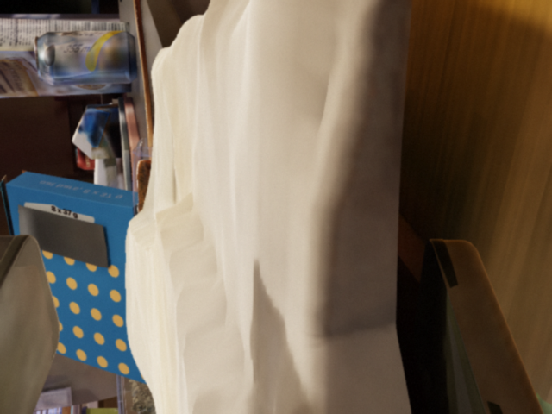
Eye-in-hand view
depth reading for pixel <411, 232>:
179.8cm.
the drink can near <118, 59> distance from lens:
78.8cm.
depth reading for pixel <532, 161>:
125.1cm.
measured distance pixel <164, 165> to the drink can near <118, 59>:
55.2cm.
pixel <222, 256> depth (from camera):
14.5cm.
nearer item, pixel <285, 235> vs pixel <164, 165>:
Pixel <285, 235>.
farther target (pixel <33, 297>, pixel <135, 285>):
Pixel <135, 285>.
